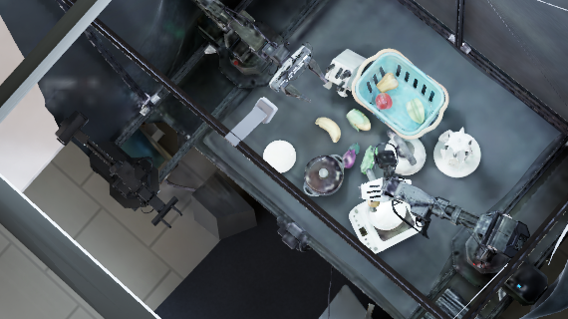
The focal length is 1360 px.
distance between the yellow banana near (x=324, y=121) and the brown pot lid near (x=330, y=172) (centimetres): 17
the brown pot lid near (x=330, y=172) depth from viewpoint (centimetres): 401
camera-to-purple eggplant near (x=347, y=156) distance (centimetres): 405
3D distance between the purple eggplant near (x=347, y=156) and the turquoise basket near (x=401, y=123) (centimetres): 19
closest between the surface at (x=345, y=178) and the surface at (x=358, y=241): surface at (x=358, y=241)
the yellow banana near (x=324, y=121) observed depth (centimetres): 408
